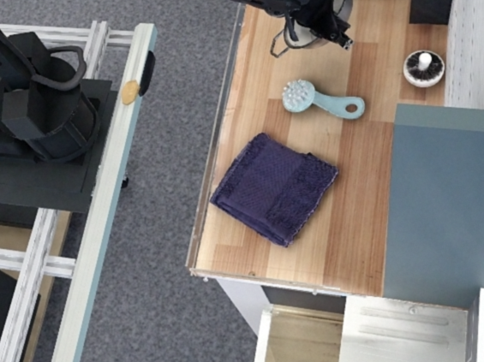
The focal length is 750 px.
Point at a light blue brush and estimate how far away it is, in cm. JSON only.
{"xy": [300, 97], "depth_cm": 85.7}
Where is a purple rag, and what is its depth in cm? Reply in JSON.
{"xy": [290, 194], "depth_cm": 82.8}
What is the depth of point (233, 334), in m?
1.39
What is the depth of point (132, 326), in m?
1.43
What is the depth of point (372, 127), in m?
0.85
